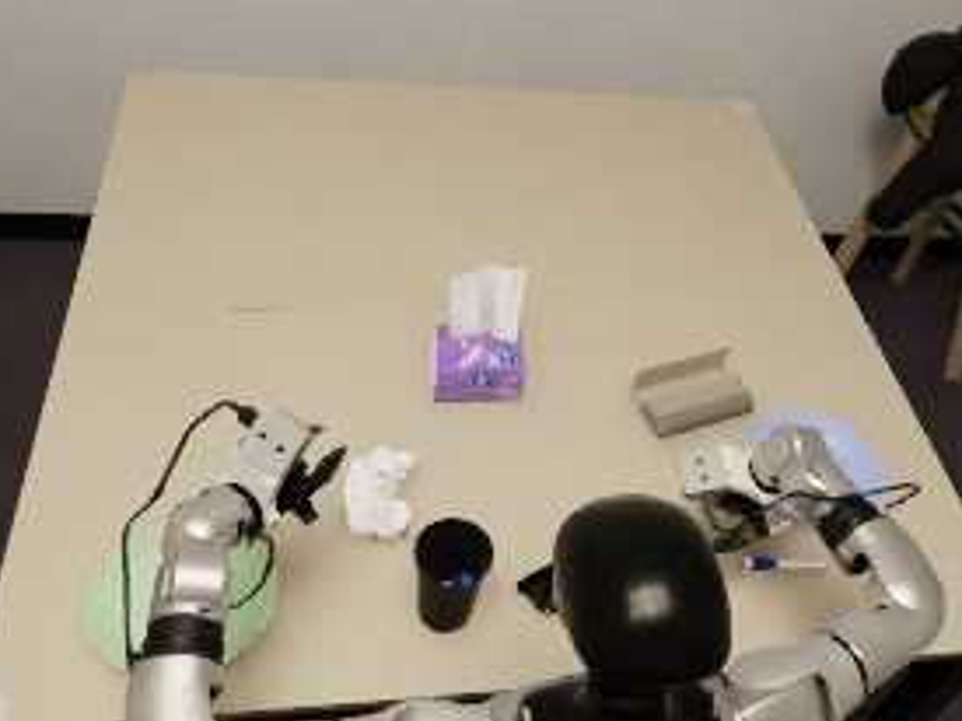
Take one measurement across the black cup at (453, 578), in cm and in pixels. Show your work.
Real size ≈ 12.8 cm
Edge pixels: (453, 518), (453, 633)
Size in the image = 633 - 518 = 115 px
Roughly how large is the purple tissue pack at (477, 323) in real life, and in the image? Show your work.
Real size ≈ 17.7 cm
Edge pixels: (477, 270), (477, 402)
Size in the image = 402 - 270 = 132 px
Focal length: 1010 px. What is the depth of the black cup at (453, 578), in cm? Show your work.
Distance from the camera = focal length × real size / size in the image = 1010 × 12.8 / 115 = 112.4 cm
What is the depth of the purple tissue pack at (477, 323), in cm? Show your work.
Distance from the camera = focal length × real size / size in the image = 1010 × 17.7 / 132 = 135.4 cm
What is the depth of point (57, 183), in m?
2.381
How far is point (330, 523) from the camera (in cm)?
117.8
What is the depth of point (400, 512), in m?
1.154
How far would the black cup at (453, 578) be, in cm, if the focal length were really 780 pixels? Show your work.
Distance from the camera = focal length × real size / size in the image = 780 × 12.8 / 115 = 86.8 cm
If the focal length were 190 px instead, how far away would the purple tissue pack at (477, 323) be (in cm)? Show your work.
Distance from the camera = focal length × real size / size in the image = 190 × 17.7 / 132 = 25.5 cm
